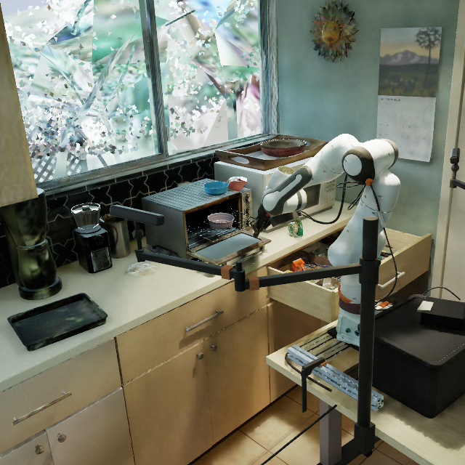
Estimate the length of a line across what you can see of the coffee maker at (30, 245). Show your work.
Real size ≈ 15.4 cm
Edge pixels: (8, 249), (47, 242)
Apparent size = sqrt((47 - 8)^2 + (249 - 242)^2) = 40 px
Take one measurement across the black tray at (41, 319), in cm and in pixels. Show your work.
Real size ≈ 29.1 cm
Edge pixels: (17, 335), (97, 305)
Apparent size = sqrt((97 - 17)^2 + (335 - 305)^2) = 85 px
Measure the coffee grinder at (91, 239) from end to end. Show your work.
Real size ≈ 30.2 cm
Edge pixels: (86, 203), (97, 272)
Apparent size = sqrt((97 - 86)^2 + (272 - 203)^2) = 70 px
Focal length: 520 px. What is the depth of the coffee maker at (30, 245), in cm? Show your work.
Depth = focal length * real size / apparent size = 520 * 15.4 / 40 = 200.2 cm
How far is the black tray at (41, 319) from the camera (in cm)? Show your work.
Depth = focal length * real size / apparent size = 520 * 29.1 / 85 = 178.0 cm
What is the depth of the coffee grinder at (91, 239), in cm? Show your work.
Depth = focal length * real size / apparent size = 520 * 30.2 / 70 = 224.3 cm
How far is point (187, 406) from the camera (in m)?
2.202
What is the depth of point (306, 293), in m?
2.261
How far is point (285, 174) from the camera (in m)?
1.966
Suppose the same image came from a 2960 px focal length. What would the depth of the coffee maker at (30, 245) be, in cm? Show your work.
Depth = focal length * real size / apparent size = 2960 * 15.4 / 40 = 1139.6 cm
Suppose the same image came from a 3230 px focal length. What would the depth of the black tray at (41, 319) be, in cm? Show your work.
Depth = focal length * real size / apparent size = 3230 * 29.1 / 85 = 1105.8 cm
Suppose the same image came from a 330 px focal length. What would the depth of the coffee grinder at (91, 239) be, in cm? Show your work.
Depth = focal length * real size / apparent size = 330 * 30.2 / 70 = 142.4 cm
